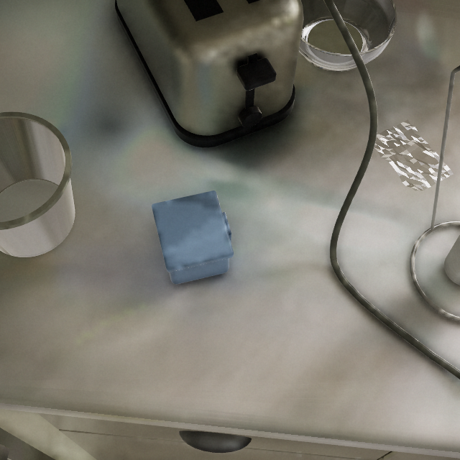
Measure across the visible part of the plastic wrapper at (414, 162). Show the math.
Physical span: about 8.9 cm
Edges: (387, 129), (433, 184)
Span in pixels = sqrt((433 - 387)^2 + (184 - 129)^2) = 72 px
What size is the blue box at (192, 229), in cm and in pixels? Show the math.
Physical span: about 8.8 cm
Edges: (185, 196), (204, 277)
Span in pixels = sqrt((204 - 185)^2 + (277 - 196)^2) = 83 px
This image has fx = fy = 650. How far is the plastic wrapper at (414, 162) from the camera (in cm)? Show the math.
Depth = focal length * physical span / span in pixels = 650 * 8.9 / 72 = 80.3 cm
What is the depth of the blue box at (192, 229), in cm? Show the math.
Depth = focal length * physical span / span in pixels = 650 * 8.8 / 83 = 68.9 cm
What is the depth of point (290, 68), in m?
0.719
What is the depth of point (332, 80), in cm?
82.8
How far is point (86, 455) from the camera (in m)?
1.122
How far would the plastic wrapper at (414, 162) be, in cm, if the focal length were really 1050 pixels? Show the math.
Depth = focal length * physical span / span in pixels = 1050 * 8.9 / 72 = 129.8 cm
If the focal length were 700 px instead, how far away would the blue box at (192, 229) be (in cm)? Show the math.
Depth = focal length * physical span / span in pixels = 700 * 8.8 / 83 = 74.2 cm
